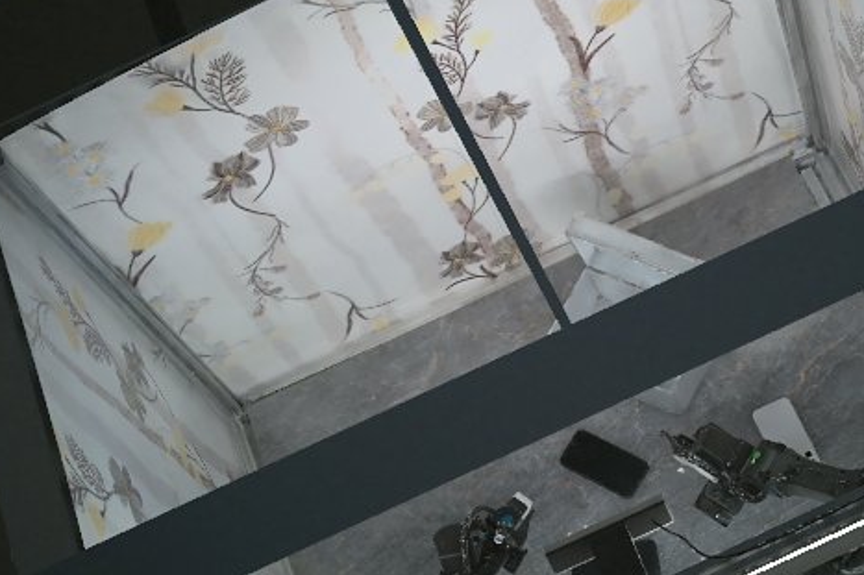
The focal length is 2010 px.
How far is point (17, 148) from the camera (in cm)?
294.1
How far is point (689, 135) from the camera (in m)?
3.624
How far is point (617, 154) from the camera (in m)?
3.587
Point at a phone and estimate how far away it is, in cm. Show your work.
Position in the image: (592, 464)
Edges: (568, 445), (641, 482)
Apparent size = √((641 - 568)² + (482 - 445)²) = 82 px
Physical size ≈ 14.9 cm
Distance = focal length × physical size / apparent size = 2010 × 14.9 / 82 = 365.2 cm
